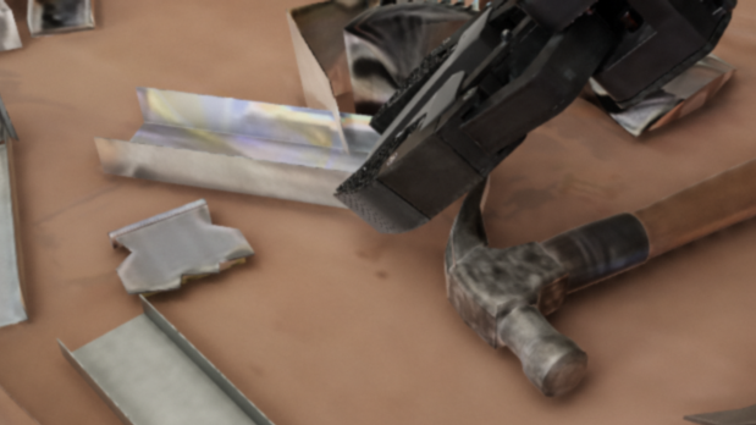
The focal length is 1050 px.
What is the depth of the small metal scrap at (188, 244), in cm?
43.2
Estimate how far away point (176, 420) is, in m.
0.379
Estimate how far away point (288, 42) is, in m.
0.574
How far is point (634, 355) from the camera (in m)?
0.399
